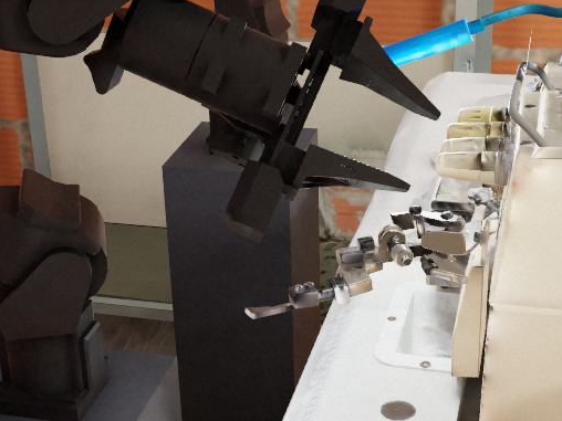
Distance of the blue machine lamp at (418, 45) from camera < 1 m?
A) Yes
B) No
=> A) Yes
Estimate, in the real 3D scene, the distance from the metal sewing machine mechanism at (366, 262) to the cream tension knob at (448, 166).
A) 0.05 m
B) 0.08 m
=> B) 0.08 m
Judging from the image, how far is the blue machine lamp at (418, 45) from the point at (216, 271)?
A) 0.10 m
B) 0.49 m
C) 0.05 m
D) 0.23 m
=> B) 0.49 m
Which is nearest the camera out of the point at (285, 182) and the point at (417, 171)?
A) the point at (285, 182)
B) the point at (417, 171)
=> A) the point at (285, 182)
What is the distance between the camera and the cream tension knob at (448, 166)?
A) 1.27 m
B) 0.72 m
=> B) 0.72 m
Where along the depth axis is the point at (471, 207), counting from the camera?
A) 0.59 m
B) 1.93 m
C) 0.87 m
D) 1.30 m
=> C) 0.87 m
